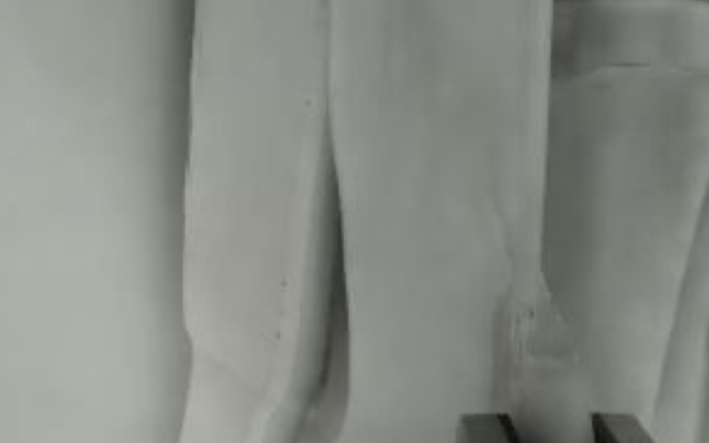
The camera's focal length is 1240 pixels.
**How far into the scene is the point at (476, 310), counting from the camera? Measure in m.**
Roughly 0.178 metres

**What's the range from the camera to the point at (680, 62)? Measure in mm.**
Roughly 223 millimetres

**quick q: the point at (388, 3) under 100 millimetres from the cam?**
No

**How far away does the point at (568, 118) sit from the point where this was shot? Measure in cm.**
Roughly 22.3 centimetres

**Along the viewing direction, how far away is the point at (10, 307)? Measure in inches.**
Roughly 9.3 inches

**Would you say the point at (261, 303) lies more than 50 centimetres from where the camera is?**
No

